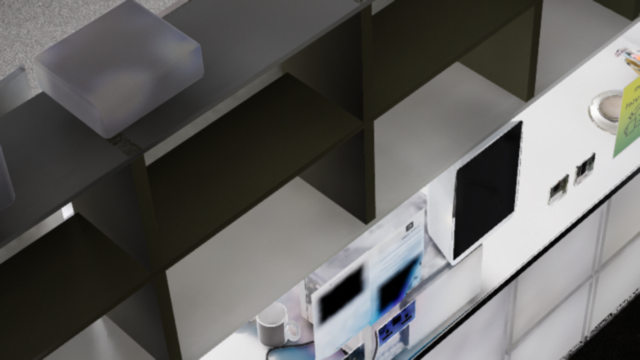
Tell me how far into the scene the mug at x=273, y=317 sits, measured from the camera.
12.9 feet
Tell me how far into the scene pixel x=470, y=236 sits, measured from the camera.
12.3 feet
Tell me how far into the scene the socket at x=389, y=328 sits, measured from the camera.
12.1 feet
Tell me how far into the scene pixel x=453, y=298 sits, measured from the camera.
12.8 feet
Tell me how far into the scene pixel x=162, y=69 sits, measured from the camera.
8.4 feet
